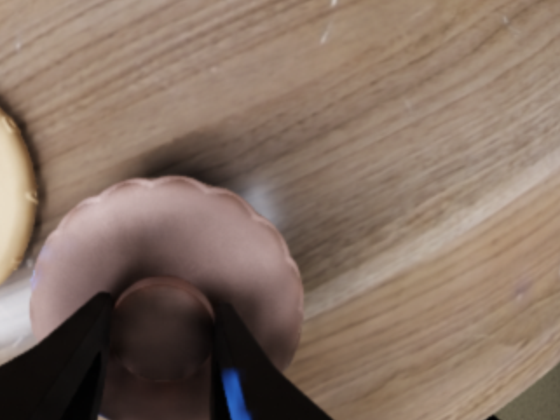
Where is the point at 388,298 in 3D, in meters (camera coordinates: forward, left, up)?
(0.189, -0.048, -0.039)

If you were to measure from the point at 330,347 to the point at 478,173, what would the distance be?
10.2 centimetres

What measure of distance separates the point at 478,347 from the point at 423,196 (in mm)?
85

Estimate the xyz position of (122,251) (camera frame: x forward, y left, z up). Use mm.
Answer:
(106, 39, -11)

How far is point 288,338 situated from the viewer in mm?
118

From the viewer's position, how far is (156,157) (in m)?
0.16

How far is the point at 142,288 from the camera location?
100 millimetres

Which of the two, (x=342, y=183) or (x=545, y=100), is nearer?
(x=342, y=183)

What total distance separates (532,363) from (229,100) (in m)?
0.21

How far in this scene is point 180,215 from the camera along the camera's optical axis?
109 millimetres

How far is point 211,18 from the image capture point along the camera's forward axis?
0.16m

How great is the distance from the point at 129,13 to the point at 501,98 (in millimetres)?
174

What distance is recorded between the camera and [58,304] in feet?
0.34

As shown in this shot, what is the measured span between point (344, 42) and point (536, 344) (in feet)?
0.61

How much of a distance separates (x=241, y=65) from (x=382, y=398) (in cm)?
16.1

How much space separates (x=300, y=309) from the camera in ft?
0.39

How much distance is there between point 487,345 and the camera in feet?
0.67

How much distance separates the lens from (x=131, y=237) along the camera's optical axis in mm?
106

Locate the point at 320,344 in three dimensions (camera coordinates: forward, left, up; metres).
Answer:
(0.185, -0.018, -0.057)
